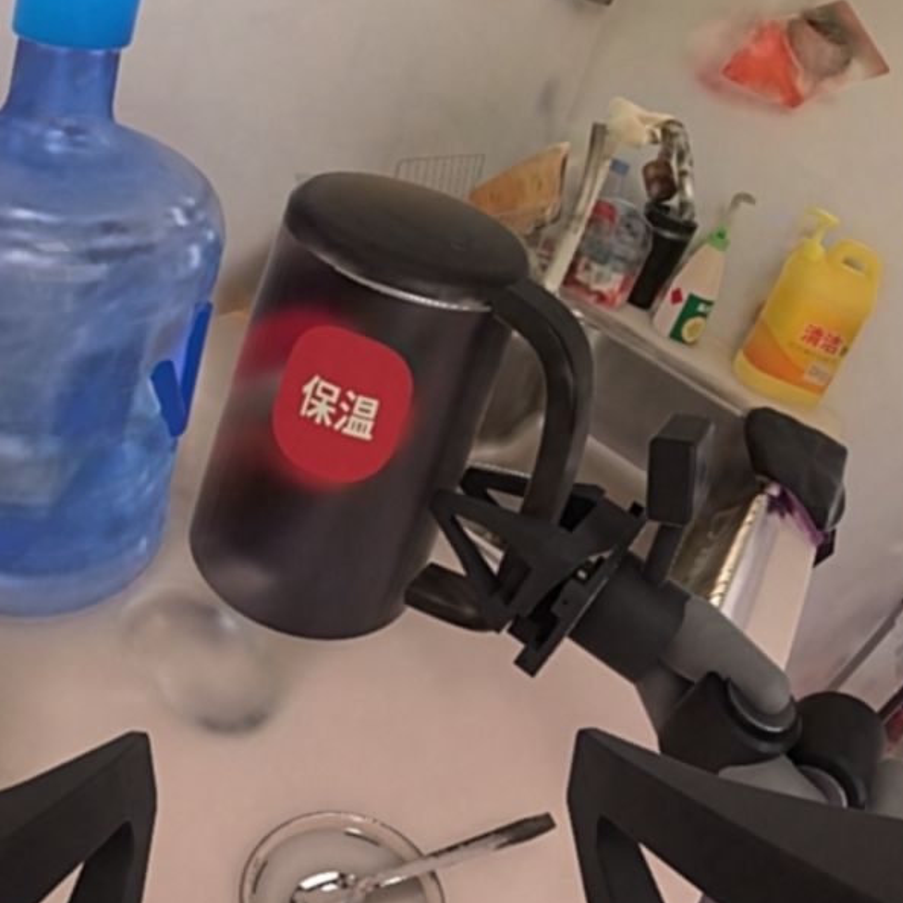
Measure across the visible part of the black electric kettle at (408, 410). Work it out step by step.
Physical size ≈ 26.2 cm
Edge pixels: (340, 639), (470, 204)
Size in pixels = sqrt((470 - 340)^2 + (639 - 204)^2) = 454 px
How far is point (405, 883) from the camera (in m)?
0.338
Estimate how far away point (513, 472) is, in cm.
90.1
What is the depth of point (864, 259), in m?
0.908
